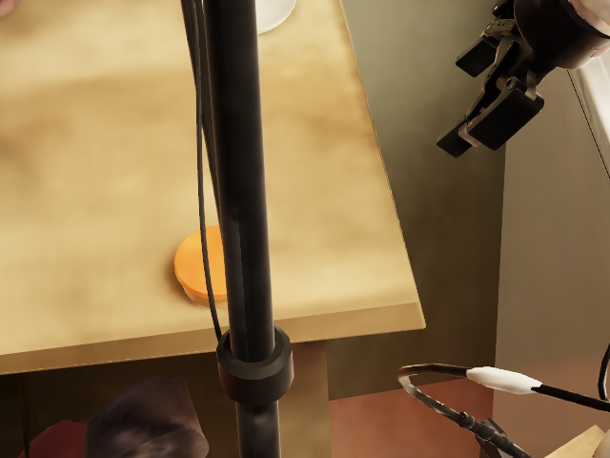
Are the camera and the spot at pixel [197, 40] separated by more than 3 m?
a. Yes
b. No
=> b.
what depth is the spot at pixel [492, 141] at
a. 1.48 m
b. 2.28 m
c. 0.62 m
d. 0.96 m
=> a.
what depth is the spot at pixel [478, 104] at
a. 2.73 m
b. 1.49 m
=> b.
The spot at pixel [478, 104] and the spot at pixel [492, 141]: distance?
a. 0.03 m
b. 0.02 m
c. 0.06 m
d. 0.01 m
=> a.
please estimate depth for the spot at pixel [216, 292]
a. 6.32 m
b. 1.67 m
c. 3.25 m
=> b.
